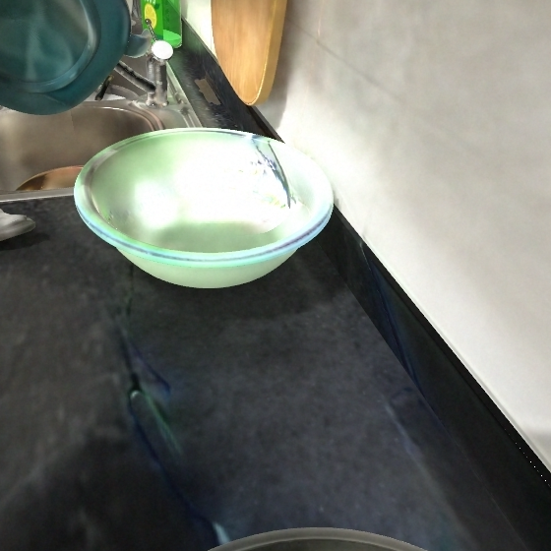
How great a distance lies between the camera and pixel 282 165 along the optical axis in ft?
1.87

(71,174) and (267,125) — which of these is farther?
(71,174)

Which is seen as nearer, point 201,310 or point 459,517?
point 459,517

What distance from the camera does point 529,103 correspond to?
0.27m

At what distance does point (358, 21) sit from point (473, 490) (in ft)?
1.41

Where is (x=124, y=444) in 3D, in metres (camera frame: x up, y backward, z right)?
(-0.134, -0.352, -0.120)

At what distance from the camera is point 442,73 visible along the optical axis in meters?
0.33

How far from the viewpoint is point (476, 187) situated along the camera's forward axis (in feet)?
1.05

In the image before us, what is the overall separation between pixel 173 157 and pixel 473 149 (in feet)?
1.28

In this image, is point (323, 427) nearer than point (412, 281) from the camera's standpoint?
Yes

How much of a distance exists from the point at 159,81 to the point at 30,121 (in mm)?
246

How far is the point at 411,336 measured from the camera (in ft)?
1.36

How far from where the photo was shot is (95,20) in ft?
0.97

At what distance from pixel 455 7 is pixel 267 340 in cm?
32.1

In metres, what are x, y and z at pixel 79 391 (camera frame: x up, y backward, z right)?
(-0.100, -0.381, -0.170)

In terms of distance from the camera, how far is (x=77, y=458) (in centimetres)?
34.0

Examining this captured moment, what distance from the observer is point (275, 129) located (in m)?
0.66
